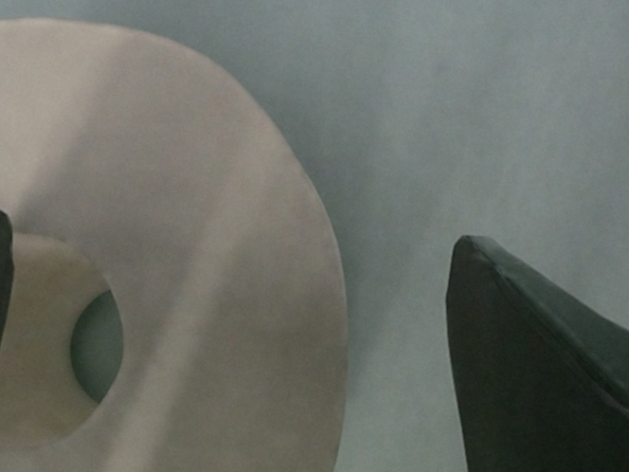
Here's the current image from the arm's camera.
Is it pixel (470, 360) or pixel (524, 468) that's closer to the camera?

pixel (524, 468)

Is it pixel (193, 152) or pixel (39, 425) that's closer to the camera?

pixel (193, 152)

Distance of pixel (12, 193) from the lens in cm? Just the number.

16.2

the camera and pixel (190, 80) less than 9 cm apart?

No.

the depth at pixel (333, 339) in cm? Just the number.

15.9

How far is pixel (190, 80) from pixel (39, 425) in cm? Just the number.

7.4

Length of the straight line joining pixel (12, 193) and pixel (333, 339) in cm? Just the number.

5.8

